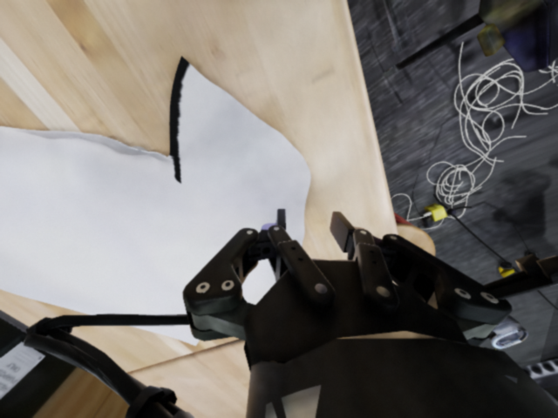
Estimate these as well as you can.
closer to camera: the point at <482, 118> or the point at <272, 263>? point at <272, 263>
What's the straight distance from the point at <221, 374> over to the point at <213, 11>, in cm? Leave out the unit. 54
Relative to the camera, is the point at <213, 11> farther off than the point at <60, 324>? Yep.
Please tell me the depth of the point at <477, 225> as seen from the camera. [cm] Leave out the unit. 133
